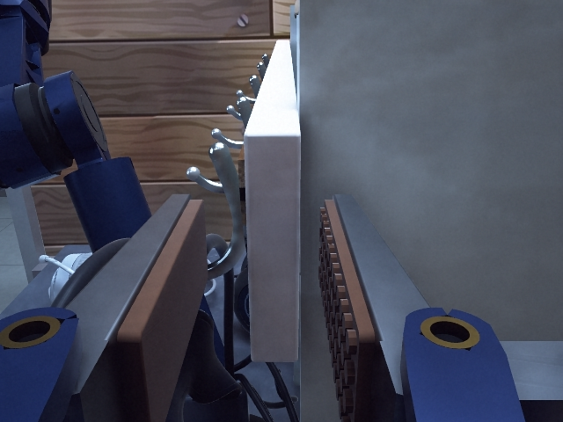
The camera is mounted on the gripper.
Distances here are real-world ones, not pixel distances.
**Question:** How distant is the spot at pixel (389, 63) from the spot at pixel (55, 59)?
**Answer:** 85.3 centimeters

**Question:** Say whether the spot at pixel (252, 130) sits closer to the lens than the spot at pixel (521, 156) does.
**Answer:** yes

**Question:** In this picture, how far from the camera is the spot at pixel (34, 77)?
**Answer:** 40.0 centimeters

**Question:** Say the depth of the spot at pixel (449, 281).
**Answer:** 15.1 centimeters

